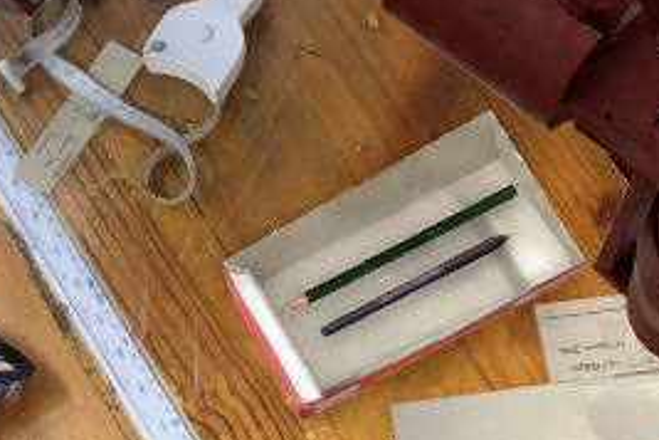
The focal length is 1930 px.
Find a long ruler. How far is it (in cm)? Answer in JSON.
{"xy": [48, 250], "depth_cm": 114.3}
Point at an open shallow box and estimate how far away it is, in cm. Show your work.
Pixel: (287, 347)
Endpoints: (259, 347), (540, 188)
Apparent size = sqrt((540 - 259)**2 + (347 - 188)**2) = 323 px
Real size ~ 19.7 cm
Distance from the camera = focal length * real size / apparent size = 1930 * 19.7 / 323 = 117.7 cm
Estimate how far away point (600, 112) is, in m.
0.816
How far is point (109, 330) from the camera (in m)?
1.127
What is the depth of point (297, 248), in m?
1.139
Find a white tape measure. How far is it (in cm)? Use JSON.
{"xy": [196, 38], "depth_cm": 117.3}
